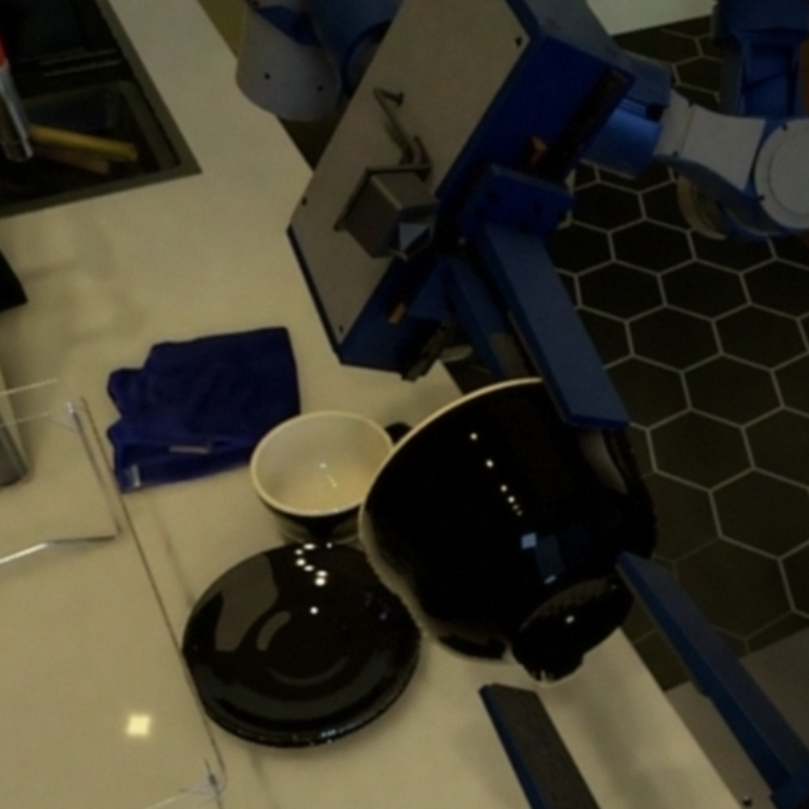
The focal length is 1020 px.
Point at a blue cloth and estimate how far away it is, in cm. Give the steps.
Location: (246, 377)
Opposite edges: (110, 425), (299, 384)
Apparent size = √((299 − 110)² + (425 − 384)²) = 193 px
True size ≈ 15.6 cm
Depth = focal length × true size / apparent size = 1020 × 15.6 / 193 = 82.4 cm
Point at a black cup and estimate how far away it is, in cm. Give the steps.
Location: (494, 530)
Opposite edges: (390, 453), (633, 602)
Apparent size = √((633 − 390)² + (602 − 453)²) = 285 px
True size ≈ 9.4 cm
Depth = focal length × true size / apparent size = 1020 × 9.4 / 285 = 33.6 cm
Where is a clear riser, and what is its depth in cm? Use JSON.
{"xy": [43, 753], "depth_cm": 52.3}
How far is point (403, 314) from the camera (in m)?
0.41
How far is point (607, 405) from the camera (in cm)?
33.6
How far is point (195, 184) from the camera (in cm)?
108.3
